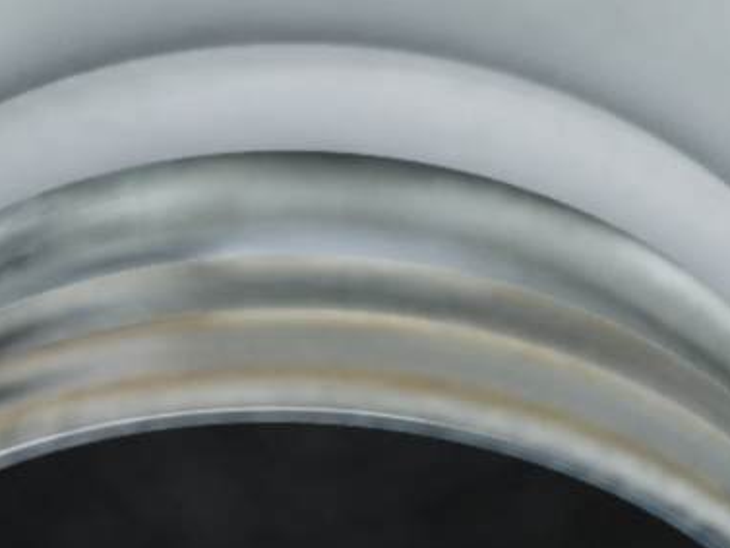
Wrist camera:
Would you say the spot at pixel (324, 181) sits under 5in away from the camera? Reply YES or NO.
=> YES.
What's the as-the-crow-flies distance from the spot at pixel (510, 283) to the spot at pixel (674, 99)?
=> 0.6in.
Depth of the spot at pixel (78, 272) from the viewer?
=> 3.0in.
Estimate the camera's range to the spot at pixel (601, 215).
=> 3.2in.
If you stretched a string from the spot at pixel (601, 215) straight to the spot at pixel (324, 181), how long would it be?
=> 0.5in.
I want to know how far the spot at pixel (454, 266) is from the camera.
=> 3.0in.
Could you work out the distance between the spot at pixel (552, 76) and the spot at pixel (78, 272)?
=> 1.0in.
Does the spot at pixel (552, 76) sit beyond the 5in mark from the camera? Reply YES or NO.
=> NO.
